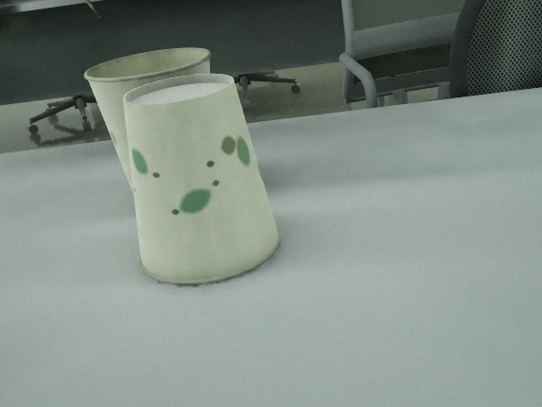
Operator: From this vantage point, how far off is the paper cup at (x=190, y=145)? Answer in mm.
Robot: About 258mm
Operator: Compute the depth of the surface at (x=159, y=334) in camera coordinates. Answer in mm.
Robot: About 246mm
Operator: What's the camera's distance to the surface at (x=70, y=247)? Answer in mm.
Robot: About 331mm
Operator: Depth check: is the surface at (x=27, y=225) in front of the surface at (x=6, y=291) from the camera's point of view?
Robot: No
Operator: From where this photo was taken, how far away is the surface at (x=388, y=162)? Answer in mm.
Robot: About 382mm
